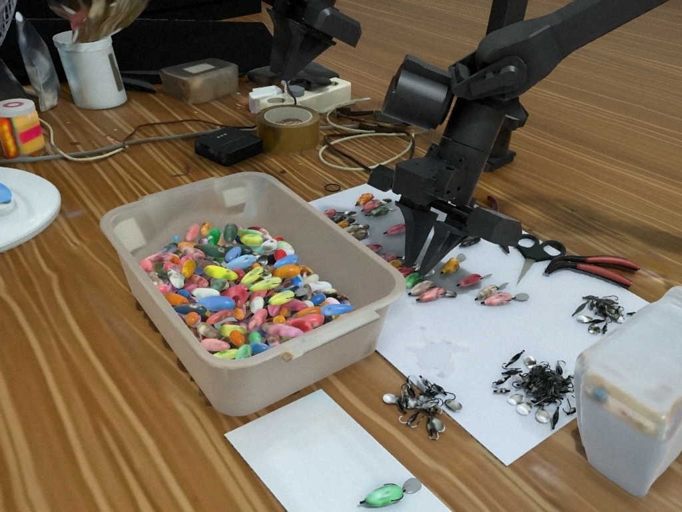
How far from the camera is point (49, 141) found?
3.497 feet

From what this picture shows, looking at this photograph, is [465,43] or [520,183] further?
[465,43]

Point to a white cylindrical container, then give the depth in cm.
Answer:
(84, 75), 115.9 cm

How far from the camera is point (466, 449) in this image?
55.3cm

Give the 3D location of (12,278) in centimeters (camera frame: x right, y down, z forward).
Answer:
(-38.7, 2.6, 74.1)

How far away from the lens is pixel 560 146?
1.110 m

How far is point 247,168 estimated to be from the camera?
1.001 metres

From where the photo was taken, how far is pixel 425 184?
644 mm

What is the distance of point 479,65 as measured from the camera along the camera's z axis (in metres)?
0.648

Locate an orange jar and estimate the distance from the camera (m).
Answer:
[12, 133], 0.968 m

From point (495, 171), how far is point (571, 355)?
436 millimetres

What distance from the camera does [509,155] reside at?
1029mm

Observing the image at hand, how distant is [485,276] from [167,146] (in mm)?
594

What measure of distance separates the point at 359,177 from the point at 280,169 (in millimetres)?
126

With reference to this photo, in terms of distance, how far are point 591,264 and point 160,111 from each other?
821 mm

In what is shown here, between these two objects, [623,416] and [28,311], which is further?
[28,311]

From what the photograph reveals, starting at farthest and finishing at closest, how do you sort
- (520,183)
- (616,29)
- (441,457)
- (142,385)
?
(616,29) > (520,183) > (142,385) > (441,457)

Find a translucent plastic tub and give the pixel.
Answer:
(236, 380)

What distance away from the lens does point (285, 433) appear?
1.832 feet

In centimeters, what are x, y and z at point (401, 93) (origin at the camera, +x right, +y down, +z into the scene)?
(6.4, -17.2, 66.3)
